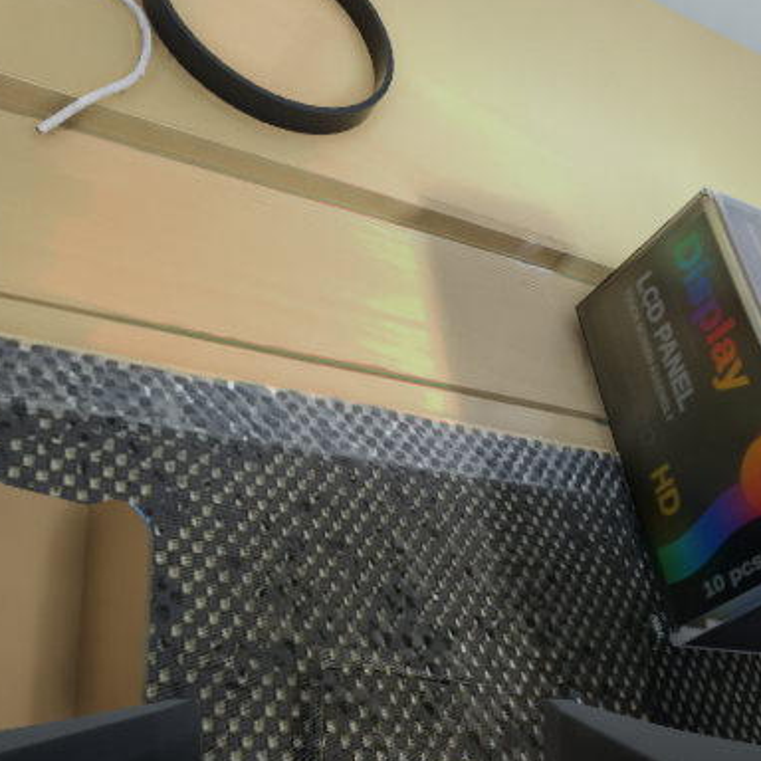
The side of the gripper that the white cable is on is the left.
Only counting the approach direction, the white cable is forward of the fingertip plane by 0.330 meters.
